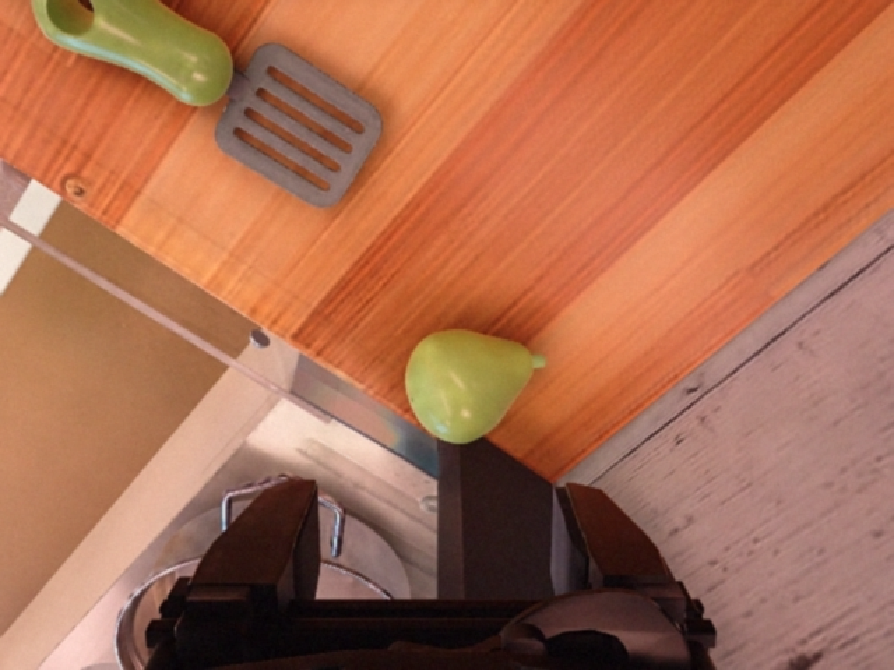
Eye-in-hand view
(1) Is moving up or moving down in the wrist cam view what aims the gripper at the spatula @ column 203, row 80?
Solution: up
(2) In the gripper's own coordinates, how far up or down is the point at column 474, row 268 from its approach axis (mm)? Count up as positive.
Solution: 50
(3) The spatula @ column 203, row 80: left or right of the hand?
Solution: left
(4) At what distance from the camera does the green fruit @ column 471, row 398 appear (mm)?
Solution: 221
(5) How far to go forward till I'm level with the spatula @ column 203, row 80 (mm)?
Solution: 30
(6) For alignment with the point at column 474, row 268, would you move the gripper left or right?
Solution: right
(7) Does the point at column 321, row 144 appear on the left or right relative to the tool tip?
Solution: left
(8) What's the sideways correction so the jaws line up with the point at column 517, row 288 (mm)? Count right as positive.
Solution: 24
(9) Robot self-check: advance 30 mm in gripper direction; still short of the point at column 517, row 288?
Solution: yes
